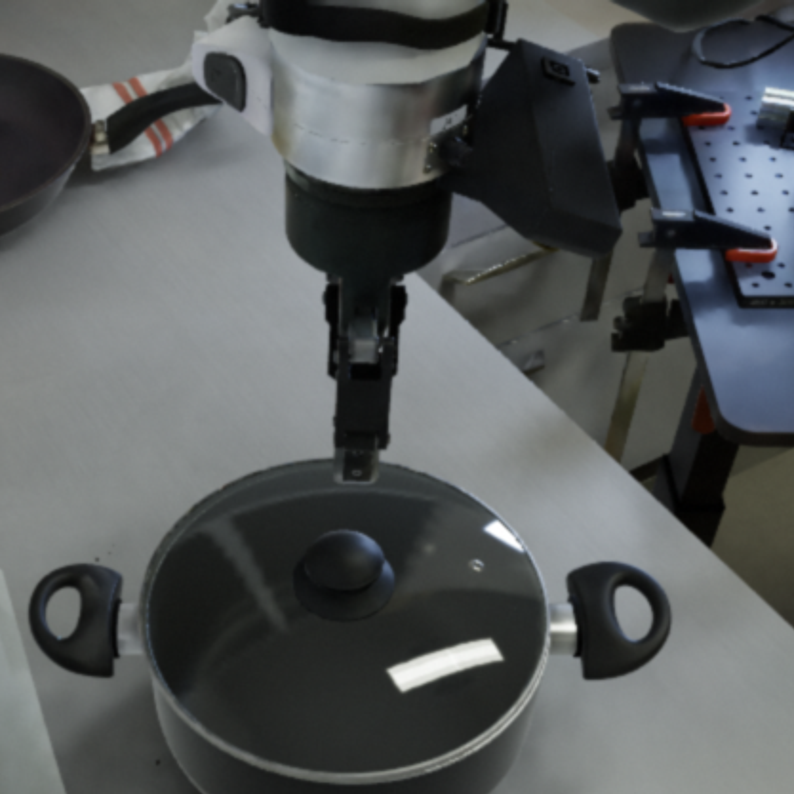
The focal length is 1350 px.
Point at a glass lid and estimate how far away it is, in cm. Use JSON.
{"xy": [244, 612], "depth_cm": 79.6}
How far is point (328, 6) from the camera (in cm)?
50.3
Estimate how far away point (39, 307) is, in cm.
120.1
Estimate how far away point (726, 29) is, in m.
1.358
